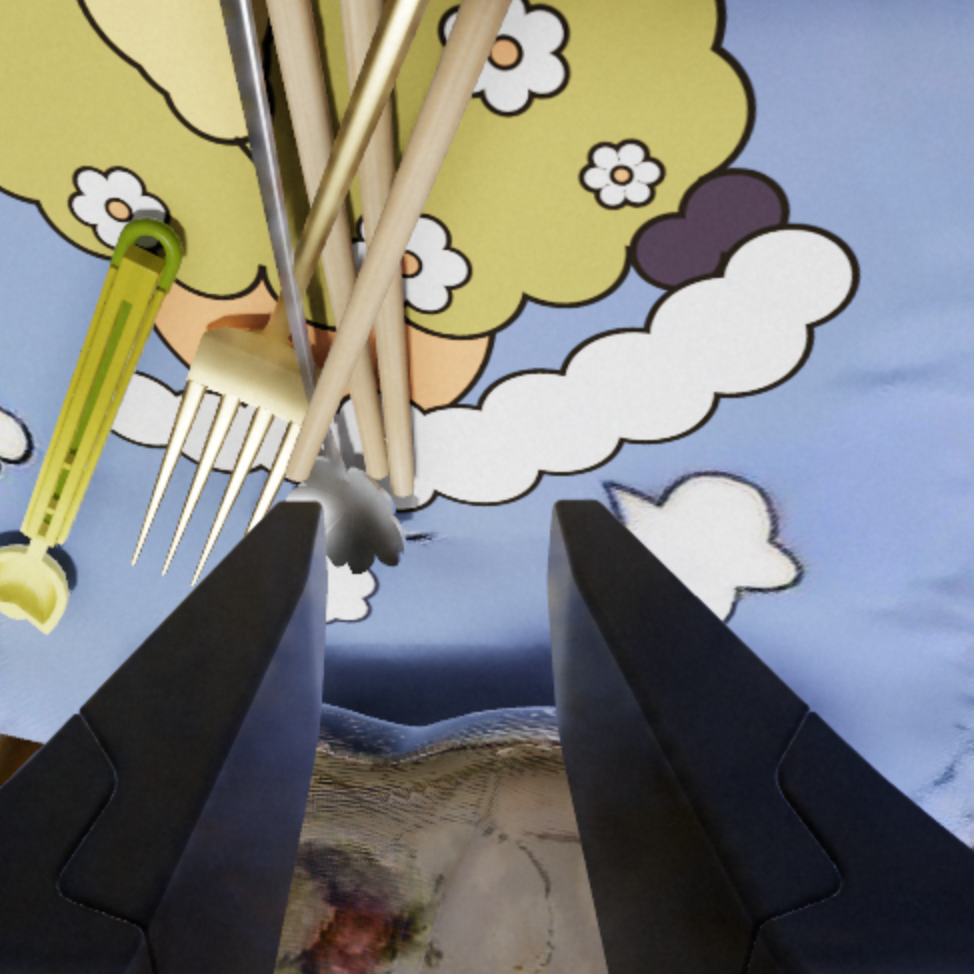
Work out how far left or right the point at (547, 733) is from the claw.
Answer: right: 2.7 cm
If you want to line up with the point at (257, 405), is it a left or a right move?
Answer: left
How far ahead along the tool axis is the point at (403, 391) from the TCP?
Answer: 9.5 cm
Which way is the point at (403, 391) from the fingertips, left or right, and how far?
Answer: left: 0.5 cm
Estimate how much forward motion is left before the fingertips draw even with the point at (547, 733).
Answer: 9.8 cm
